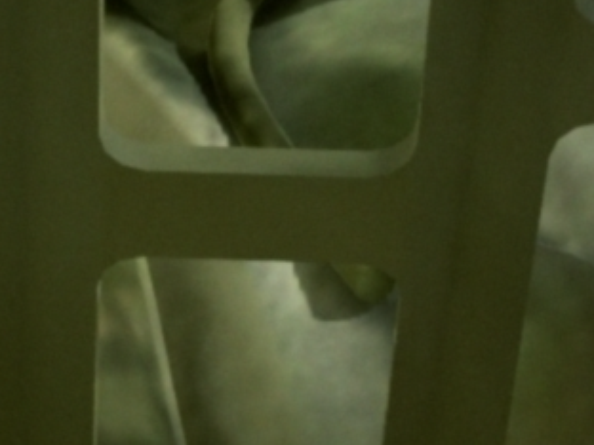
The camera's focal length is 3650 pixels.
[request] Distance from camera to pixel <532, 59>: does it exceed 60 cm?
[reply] No
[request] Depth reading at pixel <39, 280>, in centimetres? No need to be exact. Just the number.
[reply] 28
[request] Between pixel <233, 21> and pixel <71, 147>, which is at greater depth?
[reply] pixel <233, 21>
